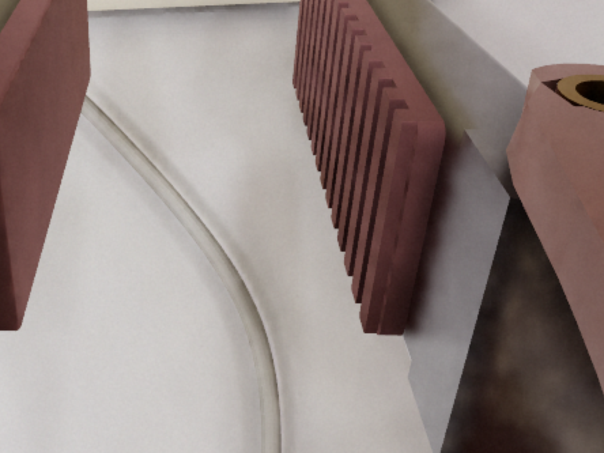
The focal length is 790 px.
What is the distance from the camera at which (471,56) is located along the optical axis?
0.067m

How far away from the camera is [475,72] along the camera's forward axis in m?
0.064

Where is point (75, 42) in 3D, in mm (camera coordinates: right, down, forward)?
(-27, -22, 93)

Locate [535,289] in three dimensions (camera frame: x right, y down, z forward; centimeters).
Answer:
(1.4, 0.4, 4.9)

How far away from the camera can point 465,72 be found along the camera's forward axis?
64 mm

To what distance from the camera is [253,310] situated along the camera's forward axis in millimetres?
133

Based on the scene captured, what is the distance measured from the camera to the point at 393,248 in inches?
2.47

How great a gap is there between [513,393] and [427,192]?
0.015 meters

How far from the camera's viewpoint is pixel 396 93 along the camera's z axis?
62mm

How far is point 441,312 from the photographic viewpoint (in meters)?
0.058

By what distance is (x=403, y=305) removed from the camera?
0.214ft

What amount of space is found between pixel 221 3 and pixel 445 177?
0.096 meters

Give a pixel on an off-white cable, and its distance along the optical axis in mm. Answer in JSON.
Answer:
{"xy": [267, 397], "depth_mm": 130}
